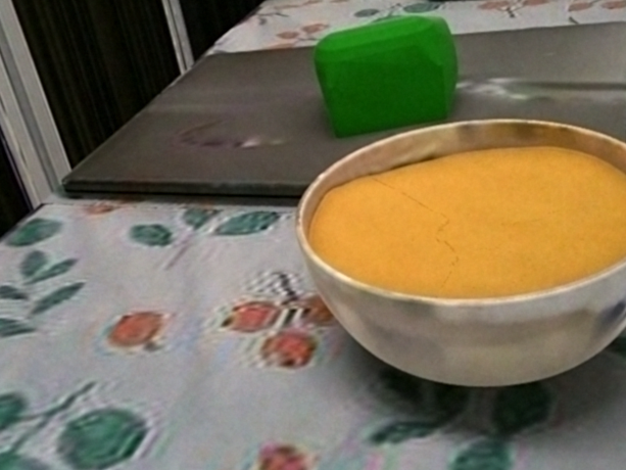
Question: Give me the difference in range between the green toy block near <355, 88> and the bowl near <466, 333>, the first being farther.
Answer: 18.7 cm

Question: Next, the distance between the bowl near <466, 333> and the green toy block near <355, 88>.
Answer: 21.6 cm

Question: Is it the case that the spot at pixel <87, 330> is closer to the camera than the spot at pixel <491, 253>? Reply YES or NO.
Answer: NO

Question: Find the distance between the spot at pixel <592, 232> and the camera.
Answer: 26.5 cm

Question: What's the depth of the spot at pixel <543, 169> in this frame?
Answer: 29.6 cm

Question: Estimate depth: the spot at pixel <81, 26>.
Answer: 73.7 cm

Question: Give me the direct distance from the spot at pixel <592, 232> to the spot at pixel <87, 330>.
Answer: 20.8 cm

